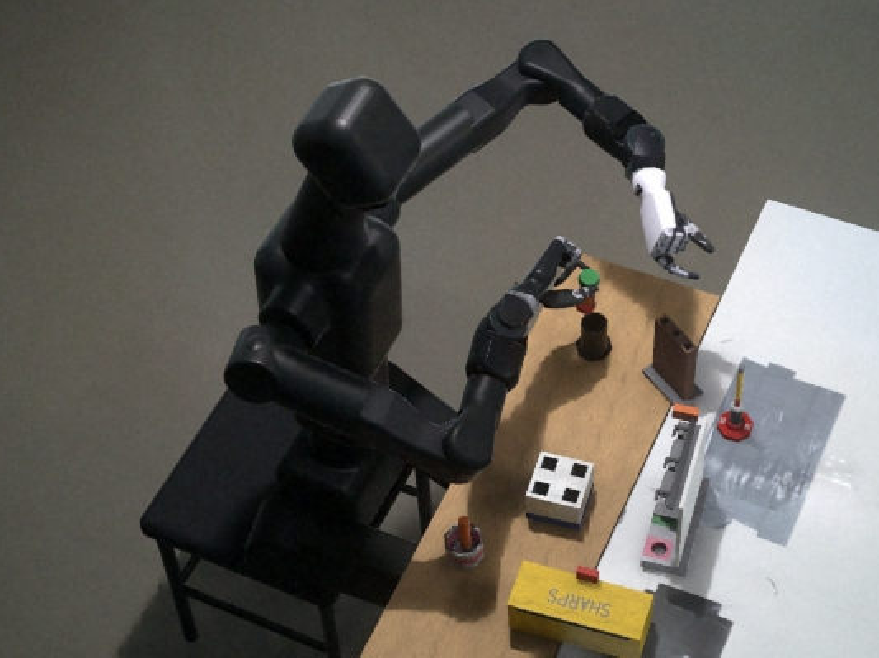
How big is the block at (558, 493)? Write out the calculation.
Physical size: about 11.2 cm
Edge pixels: (551, 524), (567, 456)
Size in the image = sqrt((567 - 551)^2 + (524 - 456)^2) = 70 px
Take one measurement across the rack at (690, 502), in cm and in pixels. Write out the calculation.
Physical size: about 26.5 cm
Edge pixels: (664, 571), (698, 409)
Size in the image = sqrt((698 - 664)^2 + (571 - 409)^2) = 166 px
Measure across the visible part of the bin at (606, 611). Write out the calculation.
Physical size: about 21.8 cm
Edge pixels: (512, 587), (649, 624)
Size in the image = sqrt((649 - 512)^2 + (624 - 587)^2) = 142 px
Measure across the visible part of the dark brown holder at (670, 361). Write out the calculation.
Physical size: about 12.8 cm
Edge pixels: (653, 342), (702, 395)
Size in the image = sqrt((702 - 653)^2 + (395 - 342)^2) = 72 px
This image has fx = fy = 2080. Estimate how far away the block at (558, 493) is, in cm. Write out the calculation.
Distance from the camera = focal length * physical size / size in the image = 2080 * 11.2 / 70 = 332.8 cm
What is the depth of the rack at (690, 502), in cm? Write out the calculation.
Distance from the camera = focal length * physical size / size in the image = 2080 * 26.5 / 166 = 332.0 cm
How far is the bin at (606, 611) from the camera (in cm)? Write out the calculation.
Distance from the camera = focal length * physical size / size in the image = 2080 * 21.8 / 142 = 319.3 cm
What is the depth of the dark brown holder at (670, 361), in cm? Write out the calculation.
Distance from the camera = focal length * physical size / size in the image = 2080 * 12.8 / 72 = 369.8 cm
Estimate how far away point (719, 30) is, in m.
5.123
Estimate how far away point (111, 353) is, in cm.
457.7
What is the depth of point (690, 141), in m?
4.902
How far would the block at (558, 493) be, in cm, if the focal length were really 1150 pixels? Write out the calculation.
Distance from the camera = focal length * physical size / size in the image = 1150 * 11.2 / 70 = 184.0 cm
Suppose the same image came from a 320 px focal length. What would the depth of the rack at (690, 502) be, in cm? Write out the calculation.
Distance from the camera = focal length * physical size / size in the image = 320 * 26.5 / 166 = 51.1 cm
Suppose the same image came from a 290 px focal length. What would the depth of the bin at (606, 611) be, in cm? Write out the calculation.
Distance from the camera = focal length * physical size / size in the image = 290 * 21.8 / 142 = 44.5 cm
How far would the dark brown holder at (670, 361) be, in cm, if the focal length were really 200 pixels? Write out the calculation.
Distance from the camera = focal length * physical size / size in the image = 200 * 12.8 / 72 = 35.6 cm
